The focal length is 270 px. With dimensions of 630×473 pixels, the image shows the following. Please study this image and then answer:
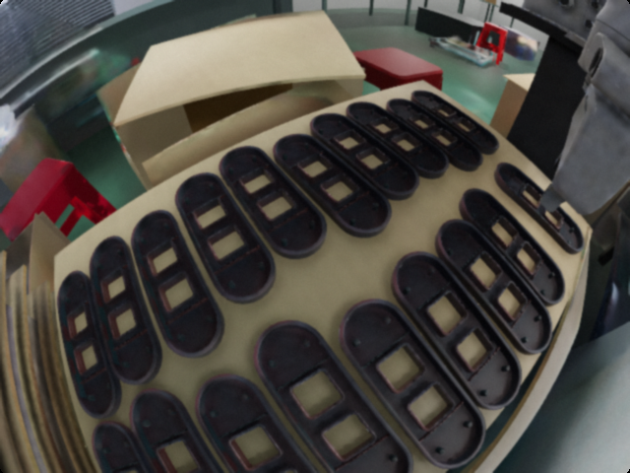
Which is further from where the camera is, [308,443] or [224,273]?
[224,273]

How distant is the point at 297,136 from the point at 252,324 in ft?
0.613

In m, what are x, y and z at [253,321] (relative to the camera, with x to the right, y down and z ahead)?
(-0.043, 0.059, 0.178)

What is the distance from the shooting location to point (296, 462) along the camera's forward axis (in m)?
0.126

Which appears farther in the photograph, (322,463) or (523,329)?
(523,329)

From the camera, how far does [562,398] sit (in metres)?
0.264

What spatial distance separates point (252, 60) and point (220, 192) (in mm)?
385

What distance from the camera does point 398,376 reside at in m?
0.157

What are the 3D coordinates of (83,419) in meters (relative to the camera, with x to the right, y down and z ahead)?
(-0.191, 0.150, 0.125)

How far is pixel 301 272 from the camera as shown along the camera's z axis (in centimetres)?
19.8

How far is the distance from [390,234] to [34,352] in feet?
1.152

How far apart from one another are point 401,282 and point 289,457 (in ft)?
0.474

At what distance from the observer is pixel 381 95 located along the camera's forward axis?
32.9 cm

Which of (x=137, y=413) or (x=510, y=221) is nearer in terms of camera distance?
(x=137, y=413)

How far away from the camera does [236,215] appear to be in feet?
0.729

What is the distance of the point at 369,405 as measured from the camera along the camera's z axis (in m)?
0.138

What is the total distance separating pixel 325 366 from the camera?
0.526 ft
